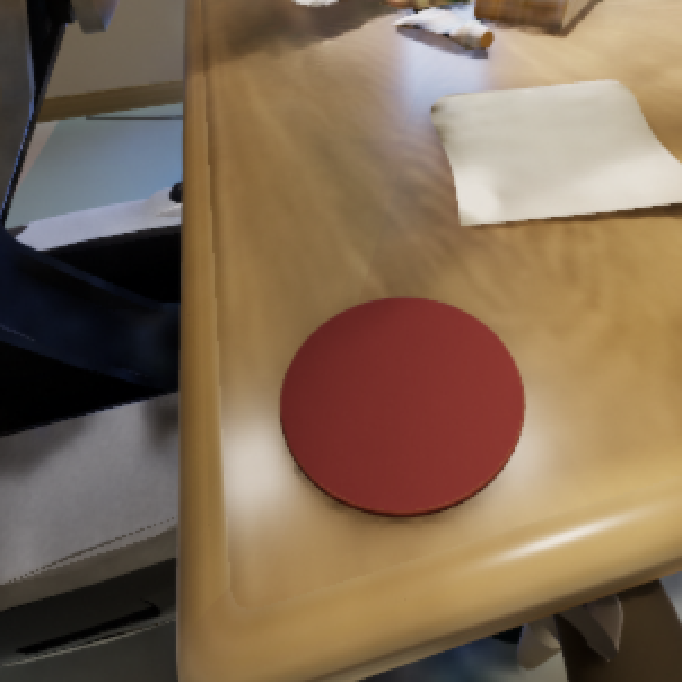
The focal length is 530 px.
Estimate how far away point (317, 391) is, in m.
0.196
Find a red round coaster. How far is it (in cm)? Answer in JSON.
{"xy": [430, 412], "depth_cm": 18.7}
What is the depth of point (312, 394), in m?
0.196
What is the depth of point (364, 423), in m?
0.186
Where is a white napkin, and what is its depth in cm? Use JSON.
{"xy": [482, 138], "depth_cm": 30.4}
